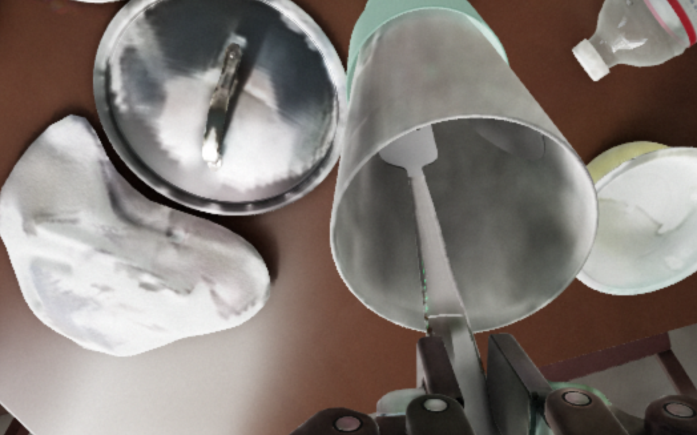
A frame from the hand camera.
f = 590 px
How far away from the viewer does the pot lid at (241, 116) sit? 45.7 centimeters
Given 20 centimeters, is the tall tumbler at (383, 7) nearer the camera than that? No
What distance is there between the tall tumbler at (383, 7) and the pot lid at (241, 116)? 17.8 centimeters
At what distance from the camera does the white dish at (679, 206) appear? 48.0 centimeters
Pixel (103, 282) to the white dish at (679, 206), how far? 48.6 centimeters
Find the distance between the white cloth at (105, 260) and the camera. 49.6 centimeters
